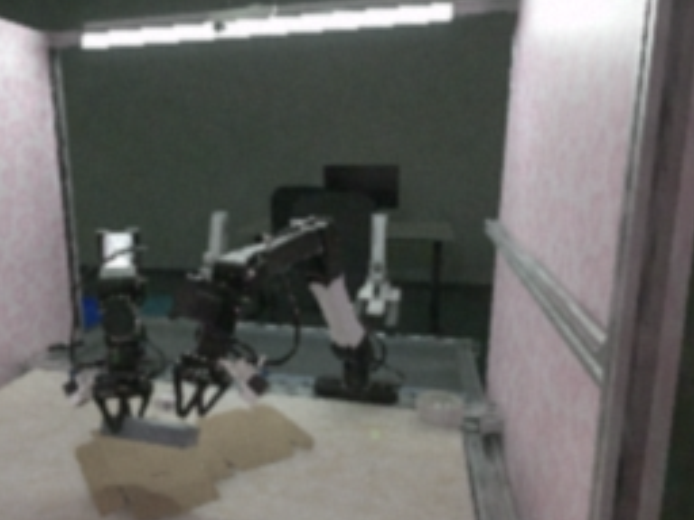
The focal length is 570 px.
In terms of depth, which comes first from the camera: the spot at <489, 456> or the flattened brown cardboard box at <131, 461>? the flattened brown cardboard box at <131, 461>
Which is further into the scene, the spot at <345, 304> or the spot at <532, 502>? the spot at <345, 304>
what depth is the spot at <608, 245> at about 67.2 centimeters
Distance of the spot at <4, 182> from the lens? about 136.2 centimeters
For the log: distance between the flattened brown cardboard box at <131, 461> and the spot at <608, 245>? about 85.4 centimeters
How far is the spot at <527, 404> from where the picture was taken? about 110.4 centimeters
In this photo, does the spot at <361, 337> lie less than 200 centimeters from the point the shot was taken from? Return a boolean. true
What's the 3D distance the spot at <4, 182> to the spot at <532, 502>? about 140.3 centimeters
